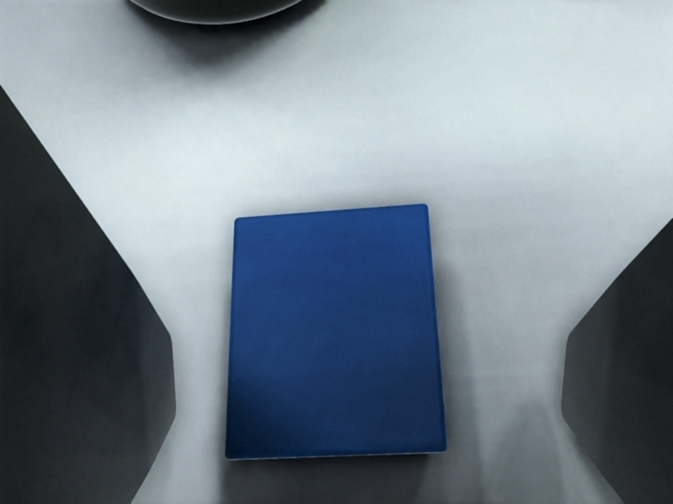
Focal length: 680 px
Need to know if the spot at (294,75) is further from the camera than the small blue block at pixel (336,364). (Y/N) Y
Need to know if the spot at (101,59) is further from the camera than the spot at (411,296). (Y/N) Y
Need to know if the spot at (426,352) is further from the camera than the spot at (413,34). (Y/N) N
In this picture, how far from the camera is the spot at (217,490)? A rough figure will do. 10 cm
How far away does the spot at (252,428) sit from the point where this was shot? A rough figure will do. 9 cm
